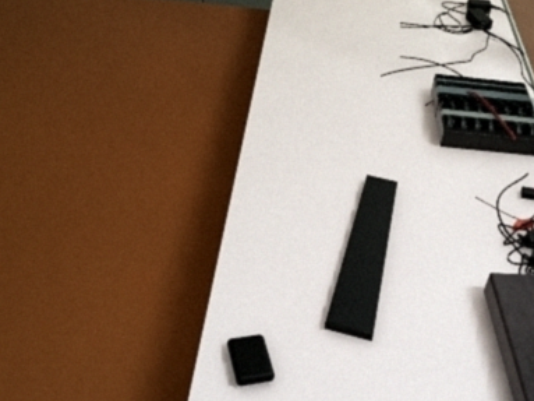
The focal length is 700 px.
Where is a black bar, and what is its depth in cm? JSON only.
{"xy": [365, 243], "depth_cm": 131.3}
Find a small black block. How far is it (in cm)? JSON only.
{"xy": [258, 361], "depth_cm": 108.5}
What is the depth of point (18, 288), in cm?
132.3
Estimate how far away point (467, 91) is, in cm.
169.8
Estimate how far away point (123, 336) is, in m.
1.269
